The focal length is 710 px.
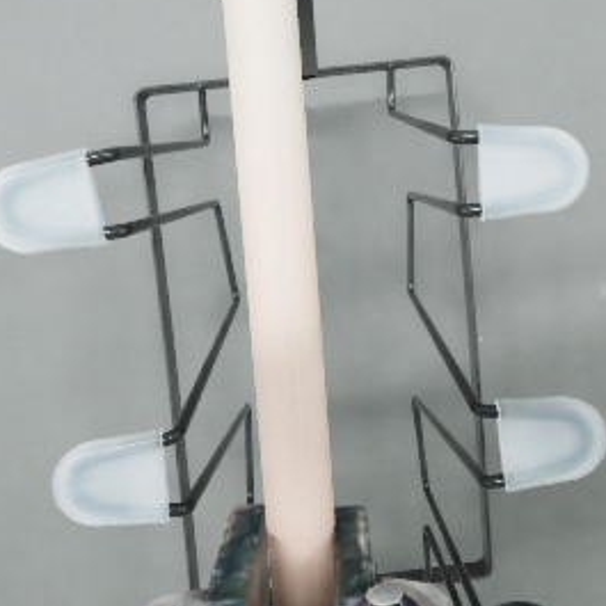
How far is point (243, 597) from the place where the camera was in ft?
0.398

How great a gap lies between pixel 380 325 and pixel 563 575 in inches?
6.55

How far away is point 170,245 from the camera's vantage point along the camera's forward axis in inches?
13.93

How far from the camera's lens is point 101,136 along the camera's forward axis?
34.6 centimetres

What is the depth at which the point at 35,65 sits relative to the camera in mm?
341

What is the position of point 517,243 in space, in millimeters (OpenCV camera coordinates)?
(109, -31, 349)

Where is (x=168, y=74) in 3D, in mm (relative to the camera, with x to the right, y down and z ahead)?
(-63, -111, 340)

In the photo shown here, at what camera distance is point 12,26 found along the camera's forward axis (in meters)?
0.338

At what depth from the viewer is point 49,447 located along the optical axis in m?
0.373

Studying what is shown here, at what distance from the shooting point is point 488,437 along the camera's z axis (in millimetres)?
366

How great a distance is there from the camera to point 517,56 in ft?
1.092

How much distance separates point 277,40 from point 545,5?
25.5 cm

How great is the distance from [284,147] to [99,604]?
33.1cm
